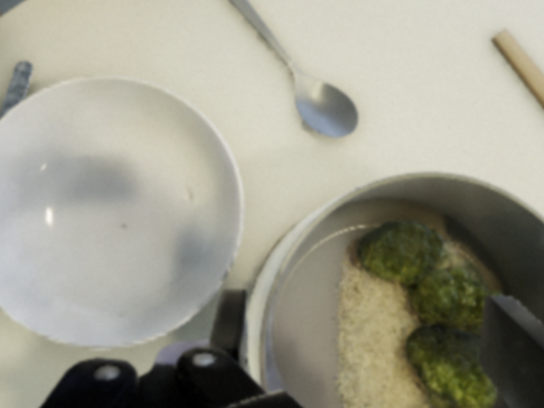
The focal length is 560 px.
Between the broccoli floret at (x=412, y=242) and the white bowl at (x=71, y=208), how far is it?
~0.244 m
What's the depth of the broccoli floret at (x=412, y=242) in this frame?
~0.394 m
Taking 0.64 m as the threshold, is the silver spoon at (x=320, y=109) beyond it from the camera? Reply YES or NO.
NO
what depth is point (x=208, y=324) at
~0.416 m
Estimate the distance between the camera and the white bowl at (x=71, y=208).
~0.403 m
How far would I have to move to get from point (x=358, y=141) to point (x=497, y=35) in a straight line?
~0.151 m
